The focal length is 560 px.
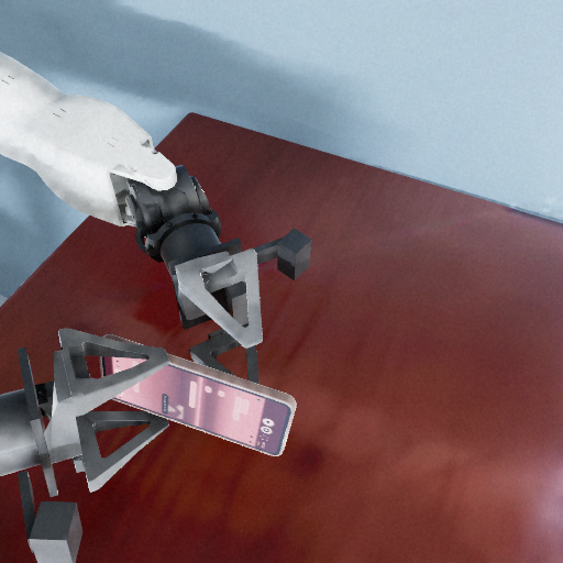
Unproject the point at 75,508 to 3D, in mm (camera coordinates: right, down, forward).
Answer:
(-131, 144, 355)

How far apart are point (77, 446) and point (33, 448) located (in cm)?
2.9

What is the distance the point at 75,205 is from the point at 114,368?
24.3cm

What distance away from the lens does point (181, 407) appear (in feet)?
1.52

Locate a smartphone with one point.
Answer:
(170,396)

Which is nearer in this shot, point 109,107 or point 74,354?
point 74,354

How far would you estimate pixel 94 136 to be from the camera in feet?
1.86

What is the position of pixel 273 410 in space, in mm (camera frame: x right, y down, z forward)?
(-6, 100, 430)

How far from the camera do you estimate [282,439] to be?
0.45 metres

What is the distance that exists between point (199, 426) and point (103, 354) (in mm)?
106

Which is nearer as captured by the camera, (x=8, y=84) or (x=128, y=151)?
(x=128, y=151)

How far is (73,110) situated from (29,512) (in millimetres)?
406

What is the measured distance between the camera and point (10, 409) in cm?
39.2

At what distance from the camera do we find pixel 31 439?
39.0 cm

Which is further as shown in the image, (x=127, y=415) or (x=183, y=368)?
(x=127, y=415)

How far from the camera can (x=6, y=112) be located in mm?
592

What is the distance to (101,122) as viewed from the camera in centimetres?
57.9

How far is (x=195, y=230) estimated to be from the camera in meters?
0.53
